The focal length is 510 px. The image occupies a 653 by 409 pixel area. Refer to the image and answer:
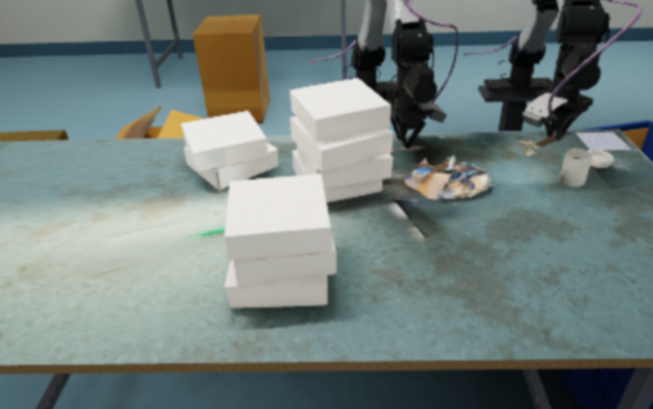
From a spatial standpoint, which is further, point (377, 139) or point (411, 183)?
point (411, 183)

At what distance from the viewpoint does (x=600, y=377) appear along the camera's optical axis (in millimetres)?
1426

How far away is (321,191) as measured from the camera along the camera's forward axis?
0.89 metres

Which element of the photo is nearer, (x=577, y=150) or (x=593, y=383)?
(x=577, y=150)

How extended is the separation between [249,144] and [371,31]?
48.9cm

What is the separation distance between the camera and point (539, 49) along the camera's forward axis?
140.4 cm

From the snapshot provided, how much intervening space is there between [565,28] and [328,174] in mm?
543

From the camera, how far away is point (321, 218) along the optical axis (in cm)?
82.4

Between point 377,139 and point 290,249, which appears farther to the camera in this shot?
point 377,139

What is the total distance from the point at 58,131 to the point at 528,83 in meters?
1.46

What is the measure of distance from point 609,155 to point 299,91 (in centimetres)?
75.9

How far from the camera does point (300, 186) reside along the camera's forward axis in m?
0.91

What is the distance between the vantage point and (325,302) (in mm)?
872

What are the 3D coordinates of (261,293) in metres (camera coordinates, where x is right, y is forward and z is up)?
(-0.109, 0.860, -0.149)

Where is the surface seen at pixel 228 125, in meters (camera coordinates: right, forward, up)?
(-0.234, 1.240, 0.188)

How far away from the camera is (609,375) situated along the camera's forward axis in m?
1.38

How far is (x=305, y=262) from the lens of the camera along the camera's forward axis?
839 mm
